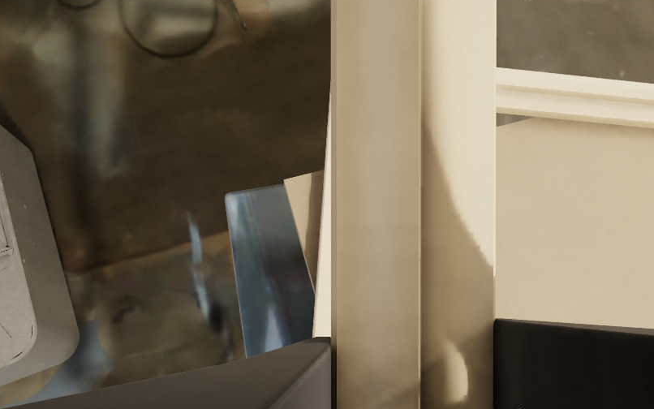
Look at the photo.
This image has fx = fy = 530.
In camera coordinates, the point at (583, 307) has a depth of 11 inches.
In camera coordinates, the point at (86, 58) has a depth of 52 inches.
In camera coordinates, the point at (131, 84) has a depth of 52 inches.
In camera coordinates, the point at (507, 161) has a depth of 12 inches.
